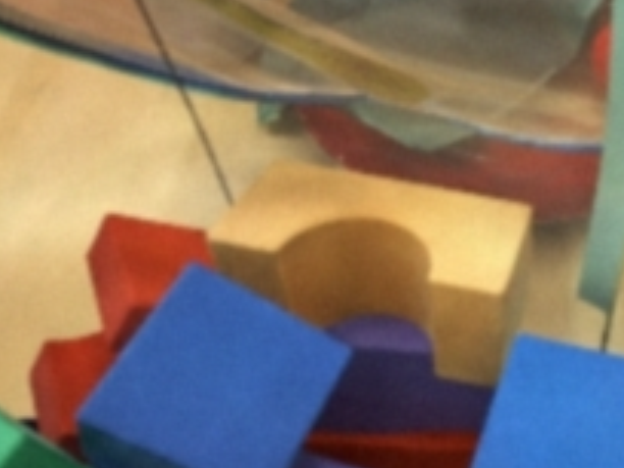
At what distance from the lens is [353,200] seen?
0.642 feet

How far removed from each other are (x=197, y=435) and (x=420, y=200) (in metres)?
0.085

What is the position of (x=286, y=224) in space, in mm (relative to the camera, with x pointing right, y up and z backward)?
(-4, 2, -191)

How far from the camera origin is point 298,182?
0.205 metres

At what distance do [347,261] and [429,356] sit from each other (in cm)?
3.8

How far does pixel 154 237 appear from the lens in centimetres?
23.2

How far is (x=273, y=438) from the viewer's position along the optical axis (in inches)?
5.75

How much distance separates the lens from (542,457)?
0.428ft

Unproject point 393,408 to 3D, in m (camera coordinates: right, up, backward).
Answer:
(0.025, -0.054, -0.217)

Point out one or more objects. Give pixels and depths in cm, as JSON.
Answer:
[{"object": "blue block", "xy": [227, 350], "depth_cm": 15.2}, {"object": "tan arch", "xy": [350, 234], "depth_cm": 19.4}]

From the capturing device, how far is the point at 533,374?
140 millimetres

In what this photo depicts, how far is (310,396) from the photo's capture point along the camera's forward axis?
5.94 inches

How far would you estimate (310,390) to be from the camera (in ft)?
0.497
